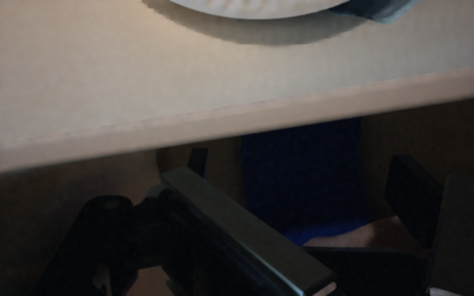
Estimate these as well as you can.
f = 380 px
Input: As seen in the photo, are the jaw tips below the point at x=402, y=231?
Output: No.
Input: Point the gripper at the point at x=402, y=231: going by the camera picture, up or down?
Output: Down.
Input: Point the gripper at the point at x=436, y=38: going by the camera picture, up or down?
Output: Up.
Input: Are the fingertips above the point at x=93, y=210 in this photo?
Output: Yes.
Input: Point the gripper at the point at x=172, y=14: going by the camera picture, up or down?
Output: Up.
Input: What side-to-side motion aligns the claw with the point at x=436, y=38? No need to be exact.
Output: 3 inches right.
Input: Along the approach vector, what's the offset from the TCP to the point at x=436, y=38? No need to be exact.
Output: 3 inches.
